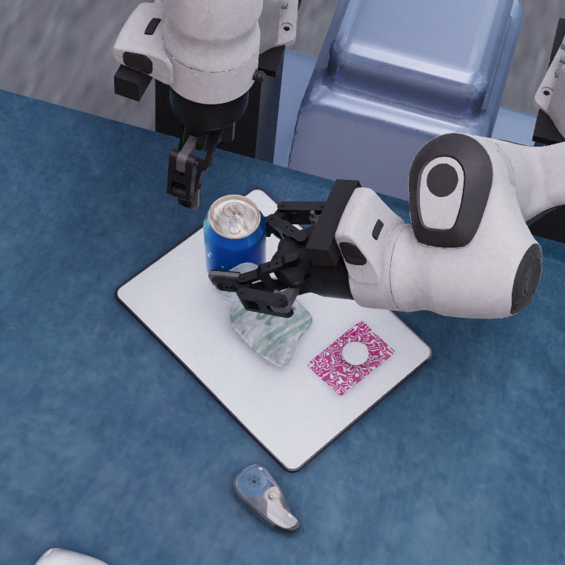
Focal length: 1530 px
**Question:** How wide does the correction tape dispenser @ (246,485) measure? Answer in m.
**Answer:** 0.04 m

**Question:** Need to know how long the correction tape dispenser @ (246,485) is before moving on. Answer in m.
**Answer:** 0.08 m

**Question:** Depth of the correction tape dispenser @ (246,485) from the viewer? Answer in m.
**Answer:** 1.61 m

